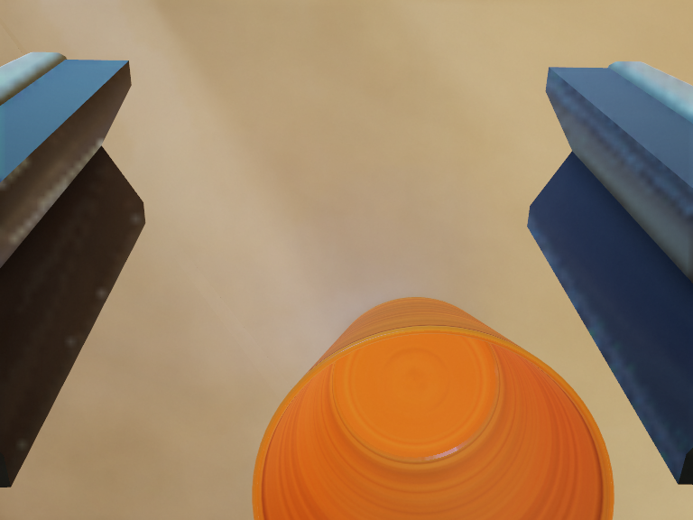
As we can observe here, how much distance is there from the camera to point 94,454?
10.10 inches

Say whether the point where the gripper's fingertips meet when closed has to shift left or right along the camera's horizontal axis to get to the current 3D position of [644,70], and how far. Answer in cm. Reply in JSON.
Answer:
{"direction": "right", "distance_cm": 3.5}

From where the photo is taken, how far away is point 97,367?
252mm

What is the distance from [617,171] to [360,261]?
169mm

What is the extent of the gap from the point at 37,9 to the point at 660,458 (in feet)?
0.784

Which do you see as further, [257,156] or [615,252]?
[257,156]

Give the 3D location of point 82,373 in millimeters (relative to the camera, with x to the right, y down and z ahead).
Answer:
(-86, 37, 252)

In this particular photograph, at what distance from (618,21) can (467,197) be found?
67 millimetres

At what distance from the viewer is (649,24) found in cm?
22.7

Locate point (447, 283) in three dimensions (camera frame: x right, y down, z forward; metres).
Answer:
(0.031, 0.007, 0.242)

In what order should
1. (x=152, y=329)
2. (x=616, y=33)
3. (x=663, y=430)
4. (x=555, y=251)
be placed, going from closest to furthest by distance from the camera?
(x=663, y=430) < (x=555, y=251) < (x=616, y=33) < (x=152, y=329)

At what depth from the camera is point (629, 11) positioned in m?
0.226

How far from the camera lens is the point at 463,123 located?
0.767 feet

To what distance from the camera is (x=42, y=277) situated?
0.072 m

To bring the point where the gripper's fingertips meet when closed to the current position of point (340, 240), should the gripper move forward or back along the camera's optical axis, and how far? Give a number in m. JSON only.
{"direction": "forward", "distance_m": 0.140}

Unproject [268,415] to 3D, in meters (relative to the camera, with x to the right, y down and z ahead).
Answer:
(-0.025, 0.051, 0.252)

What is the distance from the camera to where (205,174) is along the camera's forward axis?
0.240 m

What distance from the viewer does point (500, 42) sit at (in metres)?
0.229

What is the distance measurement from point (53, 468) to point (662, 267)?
0.774 feet

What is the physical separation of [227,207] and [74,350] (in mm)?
171

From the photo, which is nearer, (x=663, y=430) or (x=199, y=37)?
(x=663, y=430)

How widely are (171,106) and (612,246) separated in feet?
0.597

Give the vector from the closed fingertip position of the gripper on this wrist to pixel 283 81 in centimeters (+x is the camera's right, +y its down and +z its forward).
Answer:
(-1.8, -3.8, 13.3)

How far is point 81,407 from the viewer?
25.4 cm

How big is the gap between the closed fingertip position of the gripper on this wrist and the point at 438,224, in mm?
141

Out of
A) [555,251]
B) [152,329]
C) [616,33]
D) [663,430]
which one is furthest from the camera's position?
[152,329]

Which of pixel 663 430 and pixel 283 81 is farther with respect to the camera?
pixel 283 81
